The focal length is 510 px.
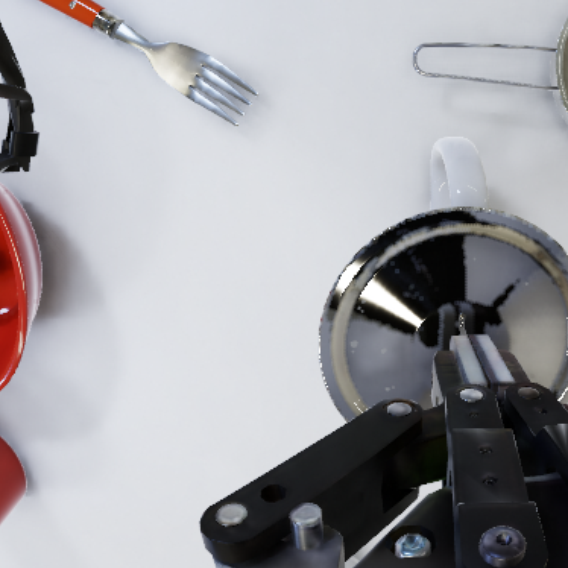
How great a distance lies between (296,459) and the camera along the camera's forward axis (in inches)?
3.81

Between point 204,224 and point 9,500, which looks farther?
point 9,500

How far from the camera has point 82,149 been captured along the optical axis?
0.942 feet

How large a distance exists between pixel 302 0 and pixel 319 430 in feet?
0.826

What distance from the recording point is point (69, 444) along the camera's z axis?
353mm

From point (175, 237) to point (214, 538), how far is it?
0.231 meters

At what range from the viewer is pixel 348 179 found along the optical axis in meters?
0.266

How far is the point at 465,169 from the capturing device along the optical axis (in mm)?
178

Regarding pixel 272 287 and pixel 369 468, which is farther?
pixel 272 287

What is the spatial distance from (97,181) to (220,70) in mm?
98

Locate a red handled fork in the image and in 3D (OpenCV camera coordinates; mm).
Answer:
(179,63), at (-60, -121, 261)

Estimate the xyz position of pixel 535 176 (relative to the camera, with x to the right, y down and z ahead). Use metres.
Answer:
(0.133, -0.059, 0.246)

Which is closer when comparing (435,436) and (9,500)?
(435,436)

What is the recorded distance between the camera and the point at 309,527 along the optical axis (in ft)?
0.260

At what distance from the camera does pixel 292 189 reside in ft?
0.894

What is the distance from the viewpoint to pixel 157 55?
259mm

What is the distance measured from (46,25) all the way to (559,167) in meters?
0.315

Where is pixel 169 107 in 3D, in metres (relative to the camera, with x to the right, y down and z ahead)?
(-0.066, -0.098, 0.271)
